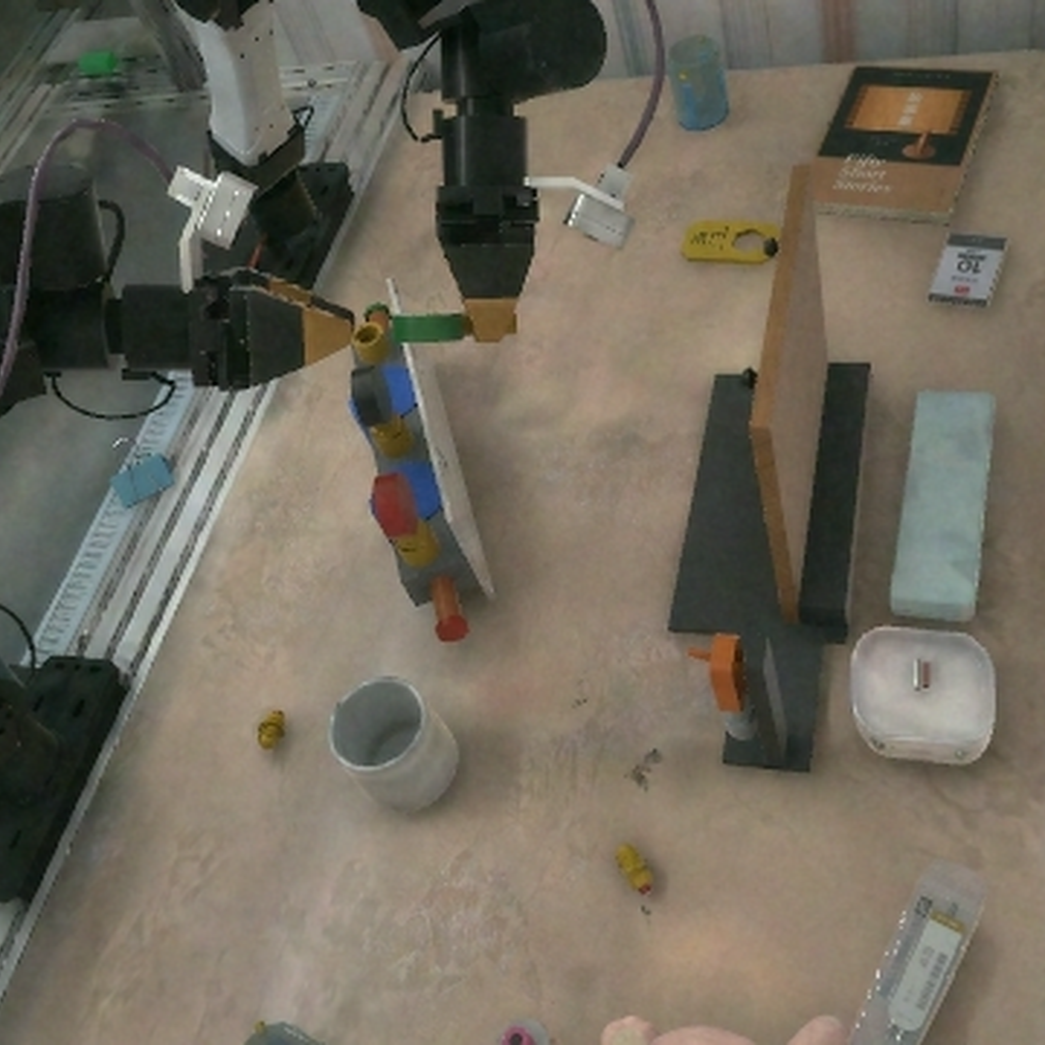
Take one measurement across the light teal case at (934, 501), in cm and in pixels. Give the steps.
True size ≈ 5.7 cm
Endpoints: (903, 498), (983, 508)
Size in pixels = √((983 − 903)² + (508 − 498)²) = 81 px
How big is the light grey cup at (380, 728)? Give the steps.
True size ≈ 9.9 cm
Endpoints: (349, 690), (437, 797)
Size in pixels = √((437 − 349)² + (797 − 690)²) = 139 px
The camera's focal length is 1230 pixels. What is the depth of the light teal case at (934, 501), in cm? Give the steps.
Distance = focal length × true size / size in pixels = 1230 × 5.7 / 81 = 86.6 cm
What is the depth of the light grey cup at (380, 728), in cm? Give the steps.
Distance = focal length × true size / size in pixels = 1230 × 9.9 / 139 = 87.6 cm
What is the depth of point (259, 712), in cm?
97.0
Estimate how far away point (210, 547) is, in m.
1.084
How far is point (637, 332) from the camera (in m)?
1.108
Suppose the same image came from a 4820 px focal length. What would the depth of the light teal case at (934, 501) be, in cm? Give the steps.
Distance = focal length × true size / size in pixels = 4820 × 5.7 / 81 = 339.2 cm
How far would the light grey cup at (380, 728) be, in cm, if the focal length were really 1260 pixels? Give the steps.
Distance = focal length × true size / size in pixels = 1260 × 9.9 / 139 = 89.7 cm
